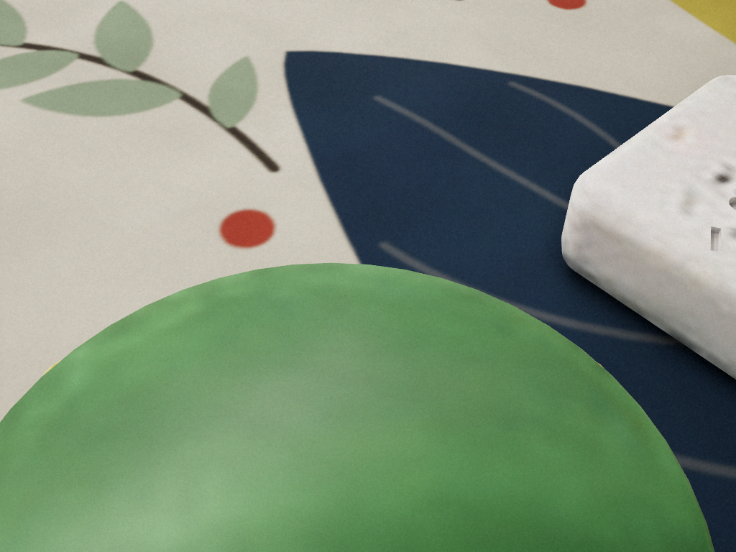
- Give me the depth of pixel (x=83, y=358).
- That's 0.075 m.
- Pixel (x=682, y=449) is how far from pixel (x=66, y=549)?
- About 0.148 m.
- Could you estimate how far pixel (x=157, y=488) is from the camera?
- 0.062 m or so.
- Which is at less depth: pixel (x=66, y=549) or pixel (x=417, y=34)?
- Pixel (x=66, y=549) is closer to the camera.
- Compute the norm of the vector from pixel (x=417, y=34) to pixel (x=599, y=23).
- I'd say 0.066 m.
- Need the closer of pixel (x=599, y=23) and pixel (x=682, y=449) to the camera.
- Pretty sure it's pixel (x=682, y=449).
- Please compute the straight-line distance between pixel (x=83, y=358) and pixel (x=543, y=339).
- Looks like 0.043 m.
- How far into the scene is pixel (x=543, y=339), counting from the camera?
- About 0.078 m.
